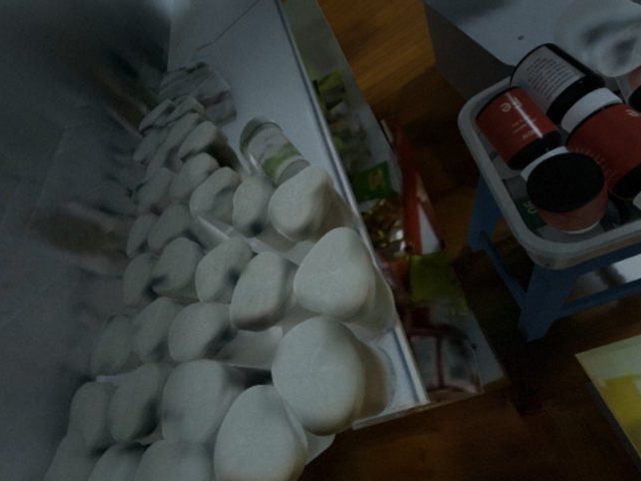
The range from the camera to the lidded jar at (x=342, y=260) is 18 cm.
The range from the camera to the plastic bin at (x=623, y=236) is 27 cm.
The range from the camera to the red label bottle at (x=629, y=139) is 27 cm.
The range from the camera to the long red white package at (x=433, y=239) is 73 cm.
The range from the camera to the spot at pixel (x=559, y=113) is 33 cm.
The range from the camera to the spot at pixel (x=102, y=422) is 23 cm.
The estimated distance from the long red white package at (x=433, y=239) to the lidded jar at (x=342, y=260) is 62 cm.
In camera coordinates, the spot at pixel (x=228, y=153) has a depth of 34 cm.
